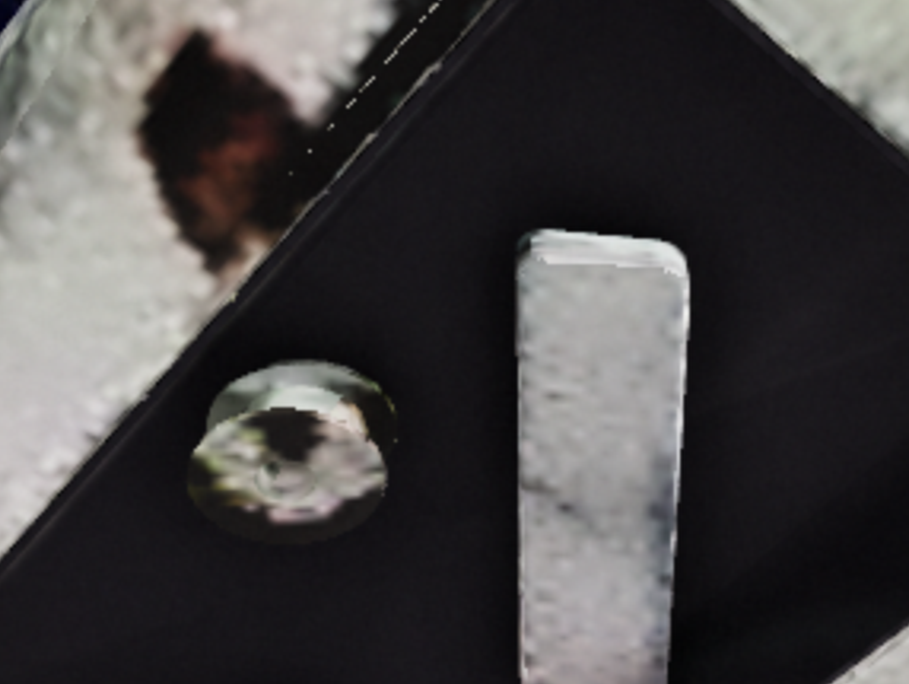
Q: Does the bobbin @ (284, 462) stretch wider than 0.04 m?
1: Yes
2: No
A: 2
